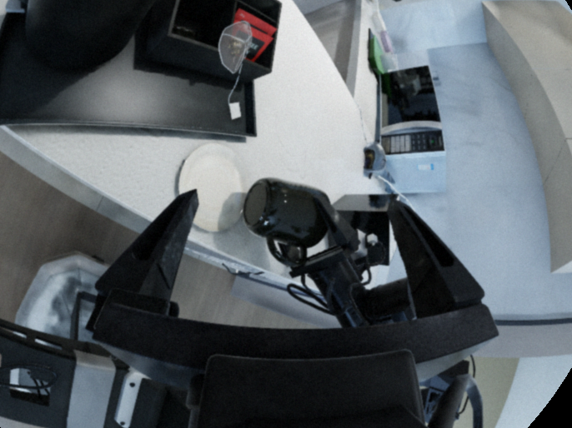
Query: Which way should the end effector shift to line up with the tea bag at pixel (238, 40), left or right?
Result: left
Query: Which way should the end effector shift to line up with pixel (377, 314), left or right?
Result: right
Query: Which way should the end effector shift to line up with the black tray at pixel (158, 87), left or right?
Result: left
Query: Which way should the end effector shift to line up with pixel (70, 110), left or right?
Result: left
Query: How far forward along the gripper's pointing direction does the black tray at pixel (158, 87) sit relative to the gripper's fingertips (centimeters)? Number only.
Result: 17.2
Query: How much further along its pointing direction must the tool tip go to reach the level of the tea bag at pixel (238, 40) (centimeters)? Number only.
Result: 19.9
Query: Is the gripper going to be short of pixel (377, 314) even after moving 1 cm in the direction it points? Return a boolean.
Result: true
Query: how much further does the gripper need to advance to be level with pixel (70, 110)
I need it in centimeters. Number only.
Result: 8.3
